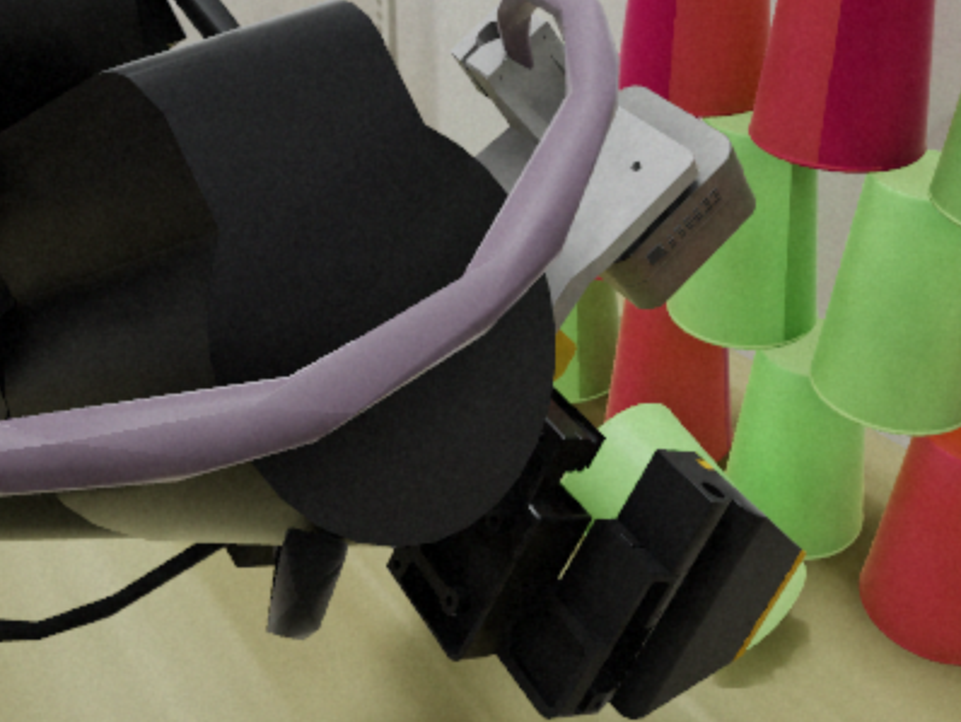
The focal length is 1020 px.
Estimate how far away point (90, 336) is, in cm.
13.0
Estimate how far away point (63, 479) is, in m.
0.095
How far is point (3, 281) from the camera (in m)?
0.156
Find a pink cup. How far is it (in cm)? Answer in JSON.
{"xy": [839, 92], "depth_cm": 31.5}
